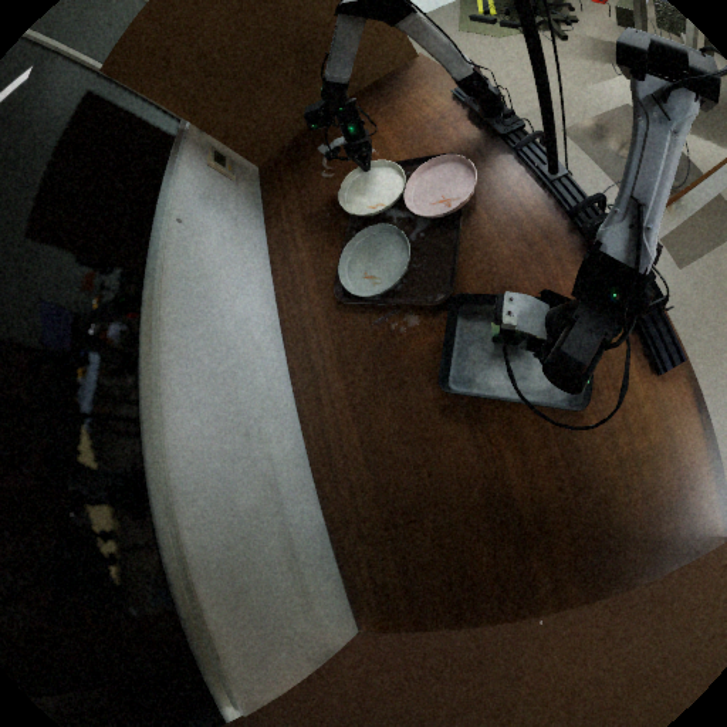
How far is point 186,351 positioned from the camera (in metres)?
0.566

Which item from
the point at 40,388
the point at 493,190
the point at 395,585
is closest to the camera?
the point at 40,388

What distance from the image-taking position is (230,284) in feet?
2.465

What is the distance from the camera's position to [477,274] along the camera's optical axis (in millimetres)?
601

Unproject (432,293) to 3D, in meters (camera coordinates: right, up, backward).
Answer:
(0.140, 0.143, -0.643)

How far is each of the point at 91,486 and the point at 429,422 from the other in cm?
59.3

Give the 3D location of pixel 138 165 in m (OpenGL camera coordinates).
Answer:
(-0.613, 0.539, -0.623)

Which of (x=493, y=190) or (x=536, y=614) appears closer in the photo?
(x=536, y=614)

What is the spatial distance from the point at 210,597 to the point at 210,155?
46.69 inches

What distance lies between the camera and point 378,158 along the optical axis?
796mm

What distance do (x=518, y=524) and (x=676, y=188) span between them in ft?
5.414

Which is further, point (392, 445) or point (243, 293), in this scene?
point (243, 293)

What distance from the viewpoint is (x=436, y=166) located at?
0.678 m

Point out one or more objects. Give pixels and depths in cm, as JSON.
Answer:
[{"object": "pale pink plate", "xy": [449, 178], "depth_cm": 65.0}, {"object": "pale blue-green plate", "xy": [382, 271], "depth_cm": 71.1}]

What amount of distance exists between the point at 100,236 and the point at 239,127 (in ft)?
2.488

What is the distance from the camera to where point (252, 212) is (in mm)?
967

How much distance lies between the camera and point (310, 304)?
81.8cm

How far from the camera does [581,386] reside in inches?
11.72
